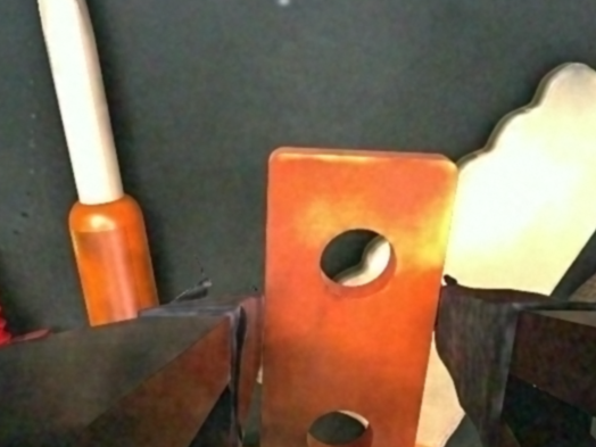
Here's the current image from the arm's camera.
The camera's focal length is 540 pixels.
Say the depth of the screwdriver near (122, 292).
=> 143 millimetres.
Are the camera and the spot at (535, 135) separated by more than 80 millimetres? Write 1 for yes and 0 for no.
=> 1
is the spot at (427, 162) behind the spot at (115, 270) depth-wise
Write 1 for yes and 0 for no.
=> 0
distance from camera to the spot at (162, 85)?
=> 145 millimetres.
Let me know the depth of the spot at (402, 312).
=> 94 millimetres.
